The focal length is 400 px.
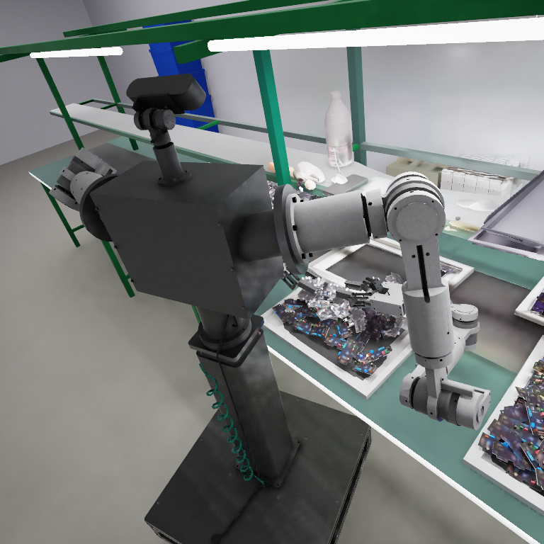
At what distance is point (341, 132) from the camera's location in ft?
4.310

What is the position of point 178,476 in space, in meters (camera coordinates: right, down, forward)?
(-0.325, 0.713, 1.385)

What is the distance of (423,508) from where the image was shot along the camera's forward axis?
5.086ft

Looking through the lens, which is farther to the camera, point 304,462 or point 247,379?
point 304,462

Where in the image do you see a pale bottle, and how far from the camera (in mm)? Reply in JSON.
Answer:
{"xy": [340, 146], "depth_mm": 1344}

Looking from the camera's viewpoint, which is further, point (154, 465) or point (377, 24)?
point (154, 465)

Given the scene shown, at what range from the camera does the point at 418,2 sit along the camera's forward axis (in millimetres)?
584

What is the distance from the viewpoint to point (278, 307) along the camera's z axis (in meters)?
1.410

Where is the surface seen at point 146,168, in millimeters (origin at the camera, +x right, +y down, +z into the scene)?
(-269, -222, 854)

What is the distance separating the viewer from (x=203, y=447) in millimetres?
1457

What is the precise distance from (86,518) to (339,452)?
121.2cm

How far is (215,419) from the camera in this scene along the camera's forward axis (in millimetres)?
1542

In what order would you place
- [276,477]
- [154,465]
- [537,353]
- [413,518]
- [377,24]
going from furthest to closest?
[154,465] → [413,518] → [276,477] → [537,353] → [377,24]

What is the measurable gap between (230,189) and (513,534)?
5.324ft

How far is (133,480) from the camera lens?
1.849 metres

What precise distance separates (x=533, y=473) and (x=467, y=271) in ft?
2.341

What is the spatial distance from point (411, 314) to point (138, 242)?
1.801 ft

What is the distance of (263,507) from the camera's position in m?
1.254
